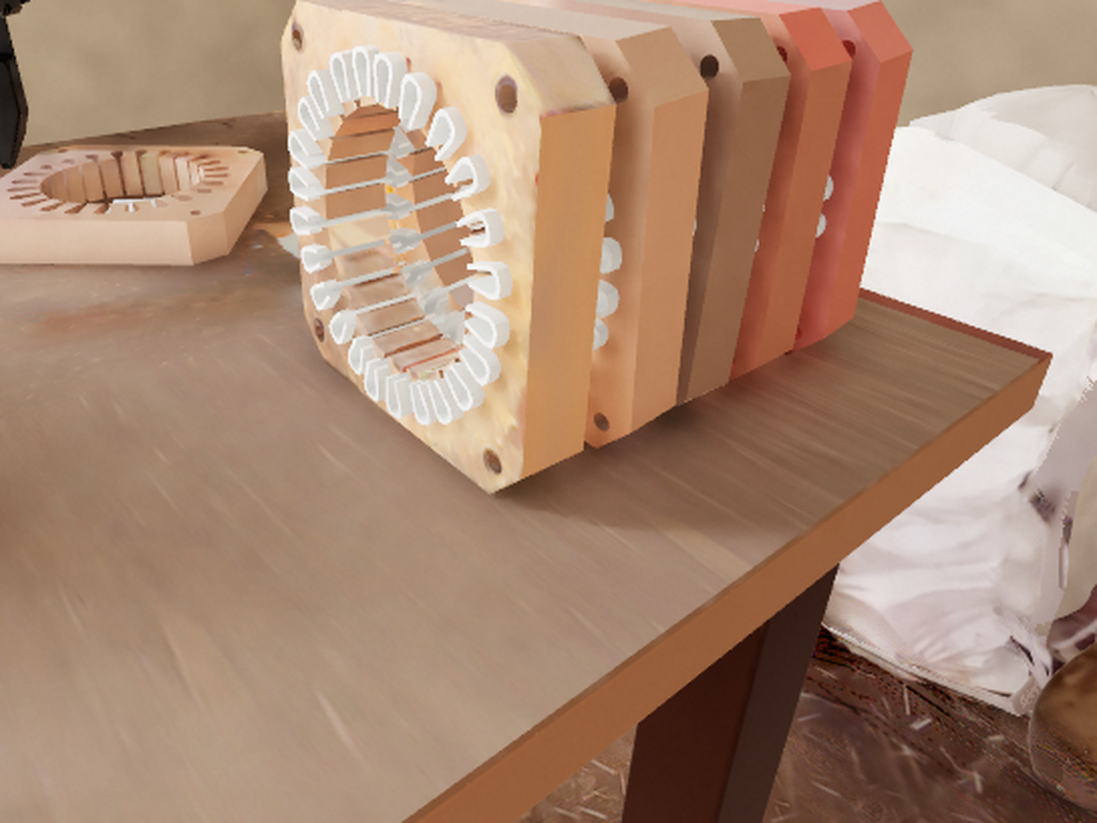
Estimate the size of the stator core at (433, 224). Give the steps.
Real size ≈ 13.0 cm
Edges: (414, 434), (454, 12)
Size in pixels = √((454 − 414)² + (434 − 12)²) = 424 px
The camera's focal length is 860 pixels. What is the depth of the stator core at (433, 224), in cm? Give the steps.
Distance = focal length × real size / size in pixels = 860 × 13.0 / 424 = 26.4 cm
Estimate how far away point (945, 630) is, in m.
1.197
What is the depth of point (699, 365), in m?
0.276
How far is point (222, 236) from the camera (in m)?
0.417
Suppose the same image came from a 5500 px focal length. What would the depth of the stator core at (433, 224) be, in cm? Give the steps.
Distance = focal length × real size / size in pixels = 5500 × 13.0 / 424 = 168.6 cm
